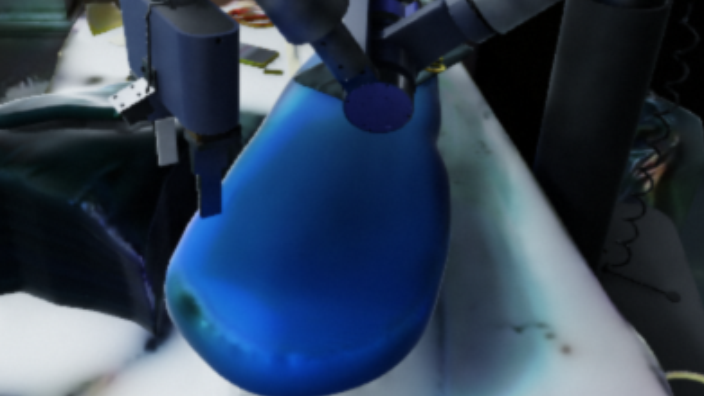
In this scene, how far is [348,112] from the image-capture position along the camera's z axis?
788 mm

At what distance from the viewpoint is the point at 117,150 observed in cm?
87.2

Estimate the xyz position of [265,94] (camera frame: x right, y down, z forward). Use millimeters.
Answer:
(-149, -181, 1341)

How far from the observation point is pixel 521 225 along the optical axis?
1047 millimetres

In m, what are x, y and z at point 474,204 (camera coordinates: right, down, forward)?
(0.179, 0.009, 1.087)

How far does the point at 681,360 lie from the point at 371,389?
2.443 ft

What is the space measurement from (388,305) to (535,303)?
288 millimetres

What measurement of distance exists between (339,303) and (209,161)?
17.9cm

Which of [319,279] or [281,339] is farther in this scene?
[319,279]

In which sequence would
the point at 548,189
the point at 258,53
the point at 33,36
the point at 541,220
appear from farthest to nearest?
1. the point at 33,36
2. the point at 258,53
3. the point at 548,189
4. the point at 541,220

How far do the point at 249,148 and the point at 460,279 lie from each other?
310 millimetres

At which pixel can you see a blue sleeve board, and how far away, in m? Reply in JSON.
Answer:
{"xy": [323, 292], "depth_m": 0.719}

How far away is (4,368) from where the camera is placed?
0.821 meters

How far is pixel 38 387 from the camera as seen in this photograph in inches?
31.50

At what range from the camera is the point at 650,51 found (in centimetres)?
112.1

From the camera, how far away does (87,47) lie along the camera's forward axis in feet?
4.814

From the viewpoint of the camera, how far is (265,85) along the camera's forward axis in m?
1.369

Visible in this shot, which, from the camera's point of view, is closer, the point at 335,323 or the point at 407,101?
the point at 335,323
